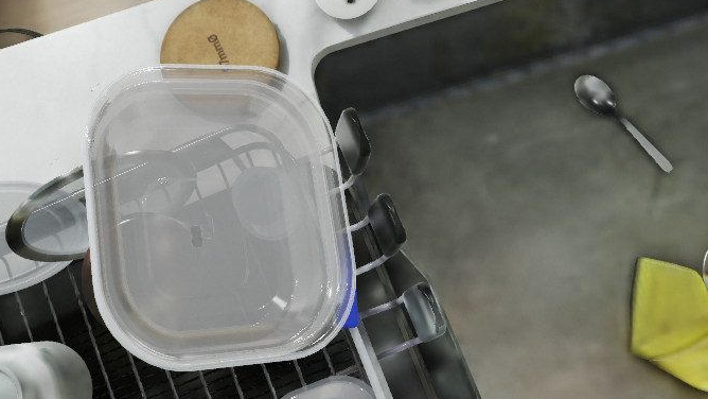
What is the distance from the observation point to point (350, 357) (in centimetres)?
65.5

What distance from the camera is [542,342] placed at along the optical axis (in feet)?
2.906

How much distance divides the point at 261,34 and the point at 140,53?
0.106 meters

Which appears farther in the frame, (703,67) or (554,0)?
(703,67)

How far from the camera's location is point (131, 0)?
1.743 metres

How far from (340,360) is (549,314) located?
1.027 ft

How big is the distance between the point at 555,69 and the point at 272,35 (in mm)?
361

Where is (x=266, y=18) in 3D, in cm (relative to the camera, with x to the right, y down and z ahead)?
(-7.1, -14.6, 69.9)

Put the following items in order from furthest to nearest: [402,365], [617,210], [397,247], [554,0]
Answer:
[617,210] > [554,0] > [402,365] > [397,247]

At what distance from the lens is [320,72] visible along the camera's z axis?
0.766 meters

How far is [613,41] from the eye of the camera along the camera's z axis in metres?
0.922

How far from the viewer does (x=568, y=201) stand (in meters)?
0.905

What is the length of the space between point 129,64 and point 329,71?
174mm

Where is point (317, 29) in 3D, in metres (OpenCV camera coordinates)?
(-0.030, -0.138, 0.705)

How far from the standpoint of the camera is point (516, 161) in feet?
3.005

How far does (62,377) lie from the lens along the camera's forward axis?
1.862 ft

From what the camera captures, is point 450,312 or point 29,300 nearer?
point 29,300
